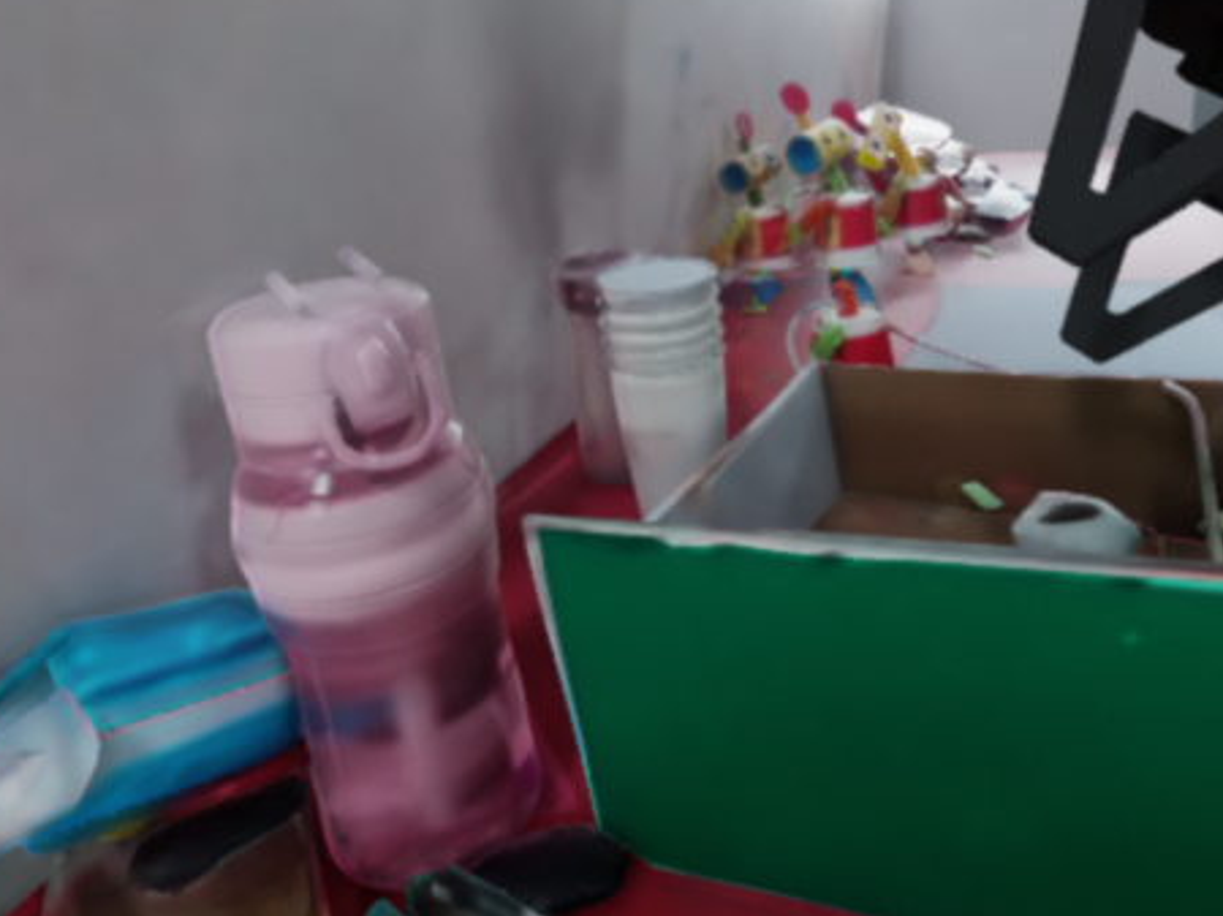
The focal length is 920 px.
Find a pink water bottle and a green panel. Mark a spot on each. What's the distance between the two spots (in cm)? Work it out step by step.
Pink water bottle: at (411, 664), depth ≈ 33.1 cm
Green panel: at (876, 721), depth ≈ 29.6 cm
Offset in the image plane ≈ 15.8 cm
Depth offset = 33.1 − 29.6 = 3.5 cm
Distance = √(offset in the image plane² + depth offset²) = √(15.8² + 3.5²) = 16.2 cm
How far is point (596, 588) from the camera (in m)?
0.321
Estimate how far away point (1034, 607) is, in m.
0.263
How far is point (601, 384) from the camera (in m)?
0.644
